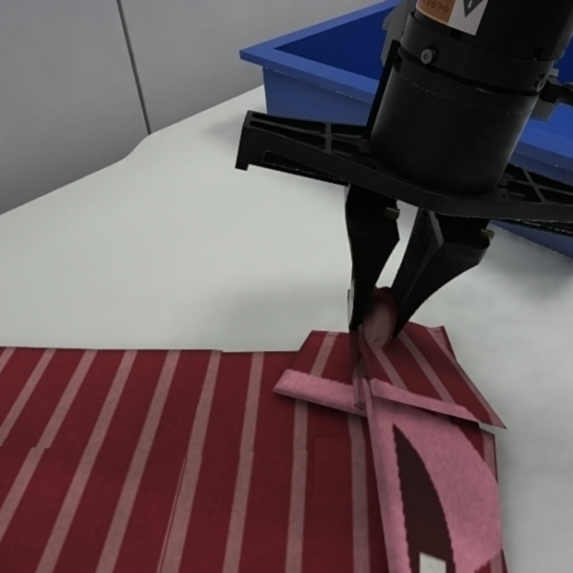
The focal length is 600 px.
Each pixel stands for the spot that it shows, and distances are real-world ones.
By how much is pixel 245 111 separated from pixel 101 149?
0.15 meters

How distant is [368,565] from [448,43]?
0.20 m

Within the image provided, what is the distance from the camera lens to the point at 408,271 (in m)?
0.29

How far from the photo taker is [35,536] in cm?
26.7

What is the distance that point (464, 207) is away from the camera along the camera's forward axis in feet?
0.77

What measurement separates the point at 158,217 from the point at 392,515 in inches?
12.78

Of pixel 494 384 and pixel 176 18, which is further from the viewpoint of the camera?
pixel 176 18

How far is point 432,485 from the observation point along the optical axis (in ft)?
0.80

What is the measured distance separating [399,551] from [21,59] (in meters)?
0.48

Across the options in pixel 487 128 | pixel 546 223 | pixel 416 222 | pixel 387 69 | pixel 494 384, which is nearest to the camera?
pixel 487 128

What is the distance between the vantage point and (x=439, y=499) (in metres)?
0.24

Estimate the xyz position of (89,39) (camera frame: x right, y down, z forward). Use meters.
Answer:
(-0.177, -0.221, 0.538)

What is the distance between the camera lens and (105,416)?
31.8 centimetres

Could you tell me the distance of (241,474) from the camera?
0.28 meters

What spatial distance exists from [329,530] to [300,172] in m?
0.15

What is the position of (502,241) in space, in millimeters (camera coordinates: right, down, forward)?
(152, -32, 421)

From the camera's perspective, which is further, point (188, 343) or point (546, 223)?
point (188, 343)

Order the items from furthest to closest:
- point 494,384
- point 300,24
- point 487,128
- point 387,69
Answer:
point 300,24
point 494,384
point 387,69
point 487,128

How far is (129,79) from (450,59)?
0.45 m

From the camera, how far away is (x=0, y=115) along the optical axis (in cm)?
50.9

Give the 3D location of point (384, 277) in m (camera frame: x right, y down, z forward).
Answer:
(0.066, -0.006, 0.399)

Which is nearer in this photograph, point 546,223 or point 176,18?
point 546,223

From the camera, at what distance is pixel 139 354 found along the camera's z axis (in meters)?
0.35
